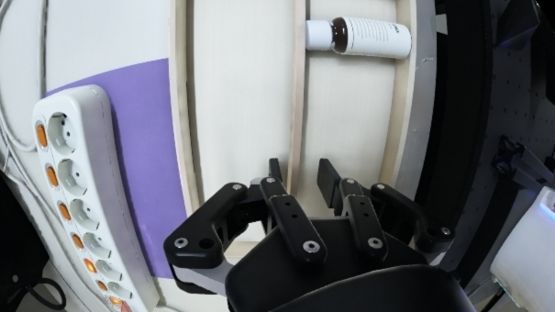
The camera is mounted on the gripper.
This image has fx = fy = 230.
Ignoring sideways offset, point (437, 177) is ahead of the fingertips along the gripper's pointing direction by 0.056 m.
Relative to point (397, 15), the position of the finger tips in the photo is lower.
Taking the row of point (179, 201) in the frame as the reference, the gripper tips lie above it.
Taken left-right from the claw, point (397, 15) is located 0.082 m right.
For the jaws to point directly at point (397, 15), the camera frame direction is up.
